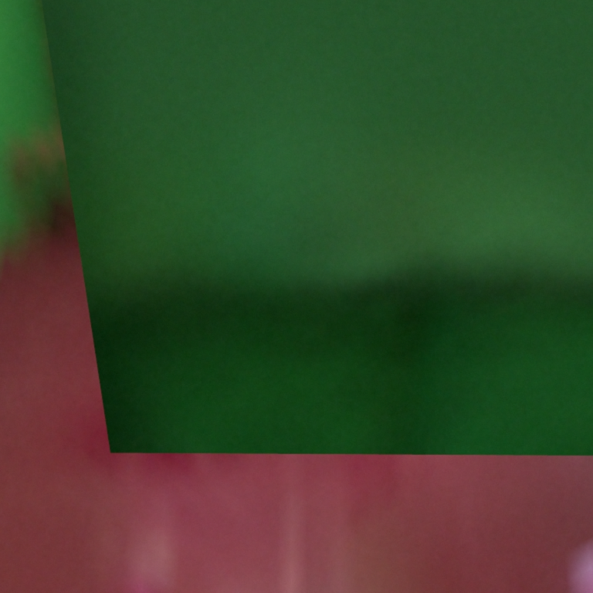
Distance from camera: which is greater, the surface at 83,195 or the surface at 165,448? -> surface at 165,448
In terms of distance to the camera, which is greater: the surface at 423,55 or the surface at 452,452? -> surface at 452,452
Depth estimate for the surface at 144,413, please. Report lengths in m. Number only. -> 2.49
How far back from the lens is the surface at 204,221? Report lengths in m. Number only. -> 2.10
